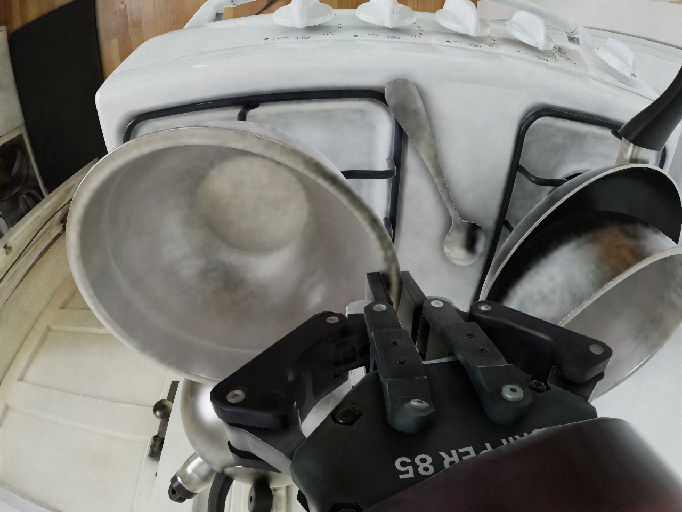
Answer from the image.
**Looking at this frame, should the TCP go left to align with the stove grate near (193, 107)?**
yes

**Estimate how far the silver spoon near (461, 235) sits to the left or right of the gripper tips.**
8.9 cm to the right, roughly.

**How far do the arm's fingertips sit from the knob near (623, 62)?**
Around 35.7 cm to the knob near (623, 62).

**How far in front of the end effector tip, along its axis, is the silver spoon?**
The silver spoon is 10.7 cm ahead.

